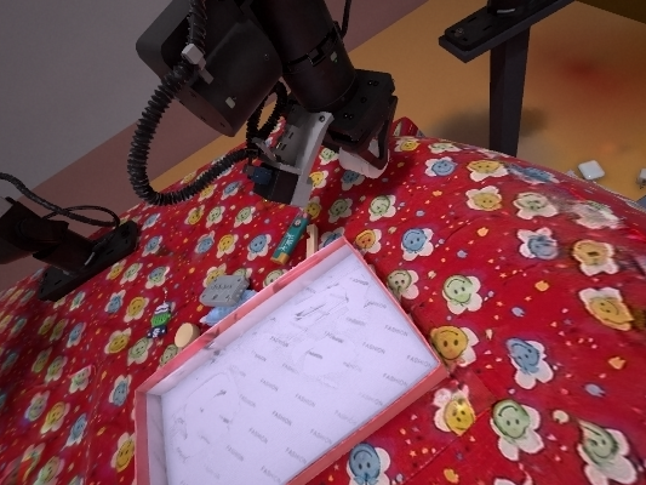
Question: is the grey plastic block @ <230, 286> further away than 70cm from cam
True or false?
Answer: false

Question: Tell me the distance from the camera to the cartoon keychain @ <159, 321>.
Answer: roughly 46.1cm

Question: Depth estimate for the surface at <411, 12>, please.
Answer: roughly 143.4cm

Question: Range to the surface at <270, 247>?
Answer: roughly 45.9cm

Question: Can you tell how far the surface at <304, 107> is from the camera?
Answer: roughly 29.3cm

